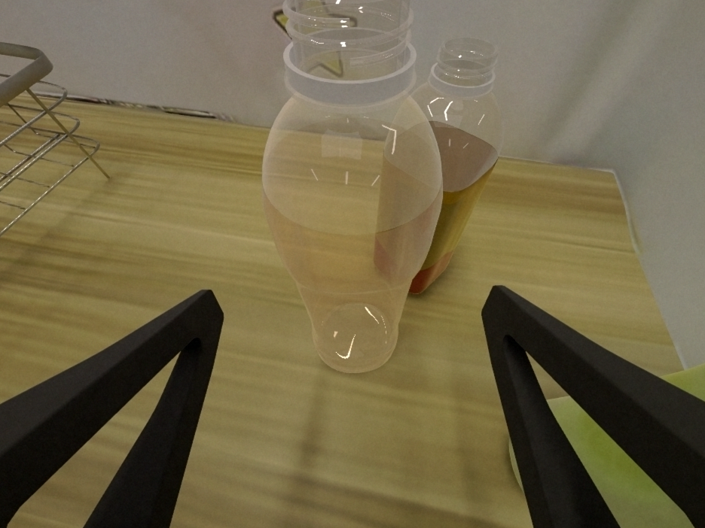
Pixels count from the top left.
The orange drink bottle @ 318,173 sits 0.070 meters from the camera.
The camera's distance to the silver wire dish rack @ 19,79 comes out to 0.240 meters.
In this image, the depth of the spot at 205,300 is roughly 0.087 meters.
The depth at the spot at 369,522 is 0.164 meters.
